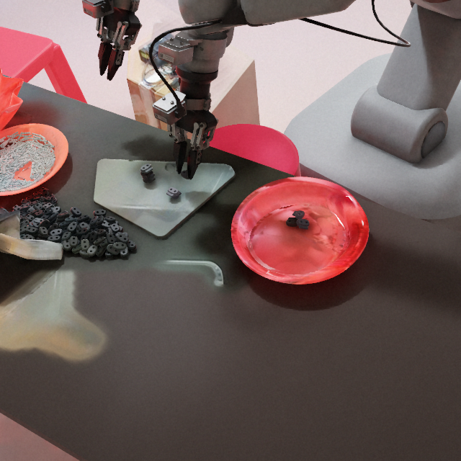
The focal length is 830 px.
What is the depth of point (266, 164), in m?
1.824
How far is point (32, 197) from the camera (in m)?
1.491
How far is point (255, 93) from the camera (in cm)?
216.5
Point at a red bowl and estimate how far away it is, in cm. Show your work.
Pixel: (335, 205)
Endpoints: (231, 230), (368, 230)
Apparent span = 368 − 231 = 137 px
Real span ≈ 21.8 cm
Depth = focal length × real span / apparent span = 830 × 21.8 / 137 = 132.1 cm
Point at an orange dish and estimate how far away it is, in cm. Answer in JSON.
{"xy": [59, 144], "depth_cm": 156.8}
